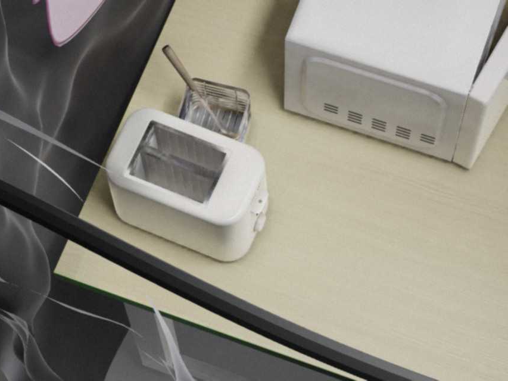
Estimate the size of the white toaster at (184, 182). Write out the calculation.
Physical span ≈ 25.1 cm
Opposite edges: (109, 152), (264, 214)
Span in pixels = √((264 − 109)² + (214 − 152)²) = 167 px
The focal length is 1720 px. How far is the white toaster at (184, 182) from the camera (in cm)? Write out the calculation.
Distance from the camera = focal length × physical span ÷ span in pixels = 1720 × 25.1 ÷ 167 = 258.5 cm
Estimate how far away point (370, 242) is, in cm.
255.9
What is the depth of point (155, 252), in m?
2.572
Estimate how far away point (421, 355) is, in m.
2.490
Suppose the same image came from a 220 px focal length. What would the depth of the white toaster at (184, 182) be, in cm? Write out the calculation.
Distance from the camera = focal length × physical span ÷ span in pixels = 220 × 25.1 ÷ 167 = 33.1 cm
